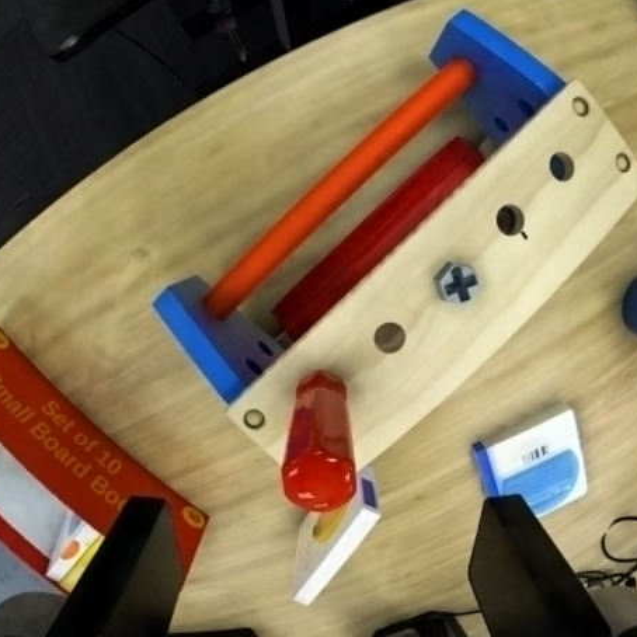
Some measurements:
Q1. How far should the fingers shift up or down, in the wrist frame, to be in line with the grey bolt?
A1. up by 30mm

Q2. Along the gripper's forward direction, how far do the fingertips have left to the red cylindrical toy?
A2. 76mm

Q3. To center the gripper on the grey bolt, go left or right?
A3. right

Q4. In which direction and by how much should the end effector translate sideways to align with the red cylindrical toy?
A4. left by 2mm

